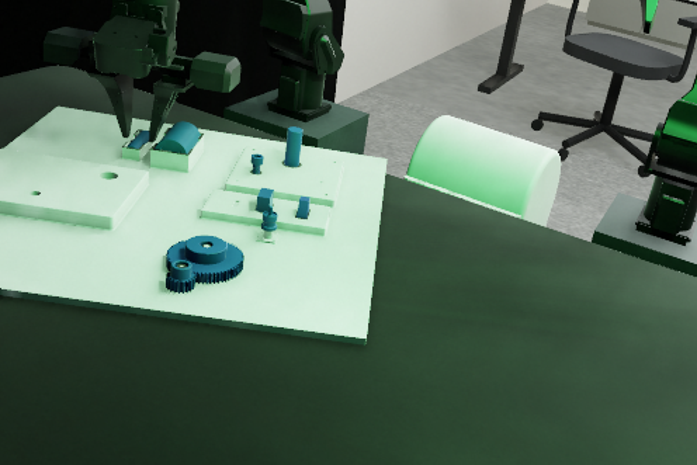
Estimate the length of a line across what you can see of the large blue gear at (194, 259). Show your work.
True size ≈ 6.3 cm
Edges: (165, 259), (244, 259)
Apparent size = 244 − 165 = 79 px
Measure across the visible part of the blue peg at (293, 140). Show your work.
True size ≈ 4.4 cm
Edges: (291, 166), (295, 126)
Apparent size = √((295 − 291)² + (166 − 126)²) = 40 px
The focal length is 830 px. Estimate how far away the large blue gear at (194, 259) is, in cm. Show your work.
Distance = focal length × true size ÷ apparent size = 830 × 6.3 ÷ 79 = 66.2 cm
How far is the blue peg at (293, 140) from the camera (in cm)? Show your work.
Distance = focal length × true size ÷ apparent size = 830 × 4.4 ÷ 40 = 91.3 cm
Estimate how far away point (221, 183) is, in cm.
85.0
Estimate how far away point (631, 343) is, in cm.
72.6
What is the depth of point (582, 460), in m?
0.57
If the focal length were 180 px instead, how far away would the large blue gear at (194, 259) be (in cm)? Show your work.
Distance = focal length × true size ÷ apparent size = 180 × 6.3 ÷ 79 = 14.4 cm
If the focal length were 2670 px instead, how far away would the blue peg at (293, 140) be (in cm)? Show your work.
Distance = focal length × true size ÷ apparent size = 2670 × 4.4 ÷ 40 = 293.7 cm
